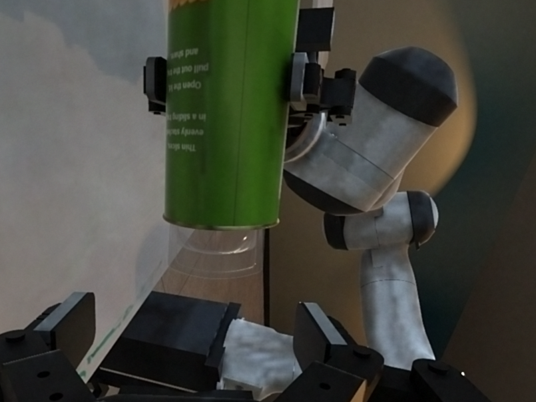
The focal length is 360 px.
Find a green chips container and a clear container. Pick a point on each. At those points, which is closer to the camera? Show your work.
Green chips container: pixel (232, 98), depth ≈ 16.9 cm
Clear container: pixel (240, 262), depth ≈ 23.2 cm
Comparison: 16.9 < 23.2
Closer to the camera: green chips container
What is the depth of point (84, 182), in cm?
34.7
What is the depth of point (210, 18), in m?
0.16
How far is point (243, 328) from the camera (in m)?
0.75
